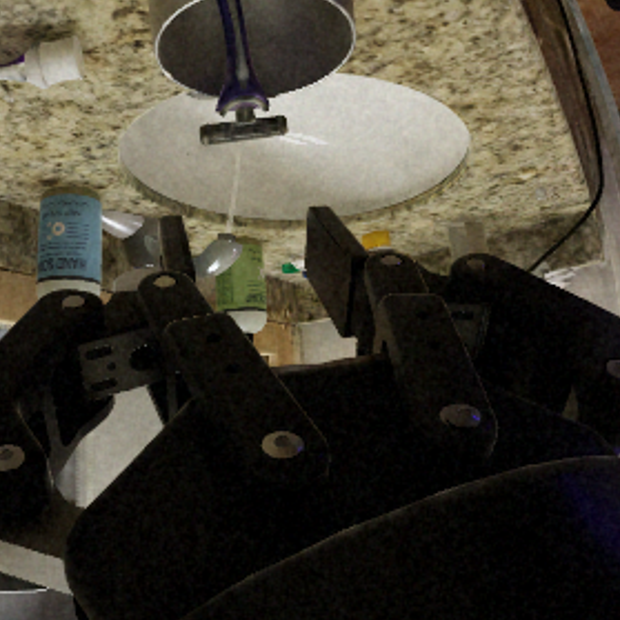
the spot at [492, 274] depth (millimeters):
132
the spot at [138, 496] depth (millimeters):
77
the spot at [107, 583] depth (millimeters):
65
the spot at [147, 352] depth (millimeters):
123
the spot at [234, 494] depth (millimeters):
79
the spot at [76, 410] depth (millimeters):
120
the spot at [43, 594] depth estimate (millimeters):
604
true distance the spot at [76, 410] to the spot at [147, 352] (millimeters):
19
